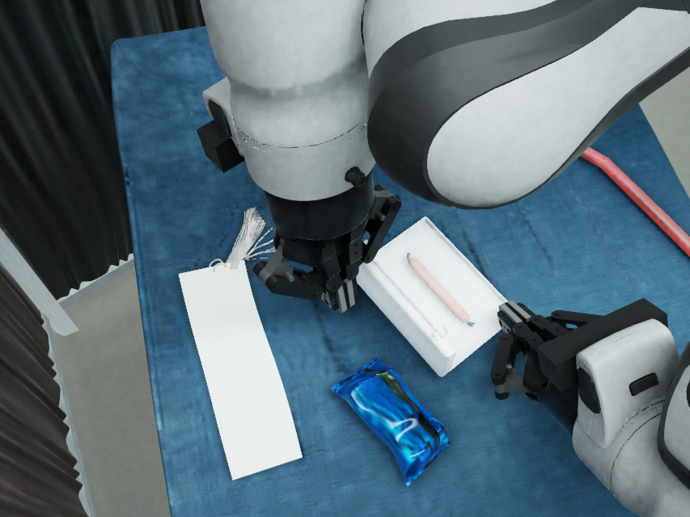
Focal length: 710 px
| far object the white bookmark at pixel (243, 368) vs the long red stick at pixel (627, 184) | The long red stick |
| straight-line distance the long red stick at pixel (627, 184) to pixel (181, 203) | 0.479 m |
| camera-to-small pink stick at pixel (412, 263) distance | 0.719 m |
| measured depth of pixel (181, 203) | 0.746 m |
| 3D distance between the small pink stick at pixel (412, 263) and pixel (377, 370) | 0.120 m |
